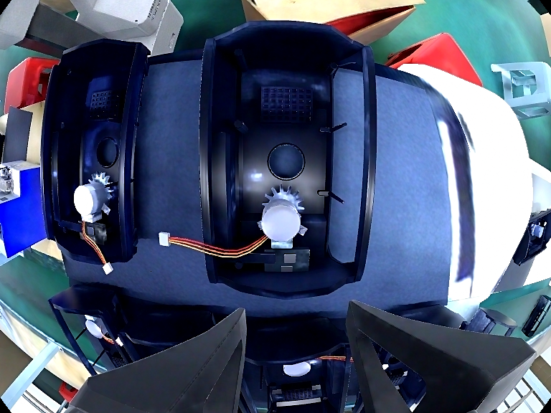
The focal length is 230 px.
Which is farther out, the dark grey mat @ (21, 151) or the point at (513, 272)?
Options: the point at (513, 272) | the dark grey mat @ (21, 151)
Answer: the point at (513, 272)
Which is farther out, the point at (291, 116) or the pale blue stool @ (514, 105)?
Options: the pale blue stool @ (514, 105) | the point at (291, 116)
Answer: the pale blue stool @ (514, 105)
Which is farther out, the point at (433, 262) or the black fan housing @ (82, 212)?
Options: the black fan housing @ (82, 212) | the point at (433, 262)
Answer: the point at (433, 262)
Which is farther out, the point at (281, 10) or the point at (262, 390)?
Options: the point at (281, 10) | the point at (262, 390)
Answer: the point at (281, 10)
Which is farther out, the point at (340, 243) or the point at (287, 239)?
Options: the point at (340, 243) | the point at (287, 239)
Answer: the point at (340, 243)
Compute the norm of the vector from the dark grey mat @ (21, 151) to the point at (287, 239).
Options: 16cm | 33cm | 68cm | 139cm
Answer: 68cm
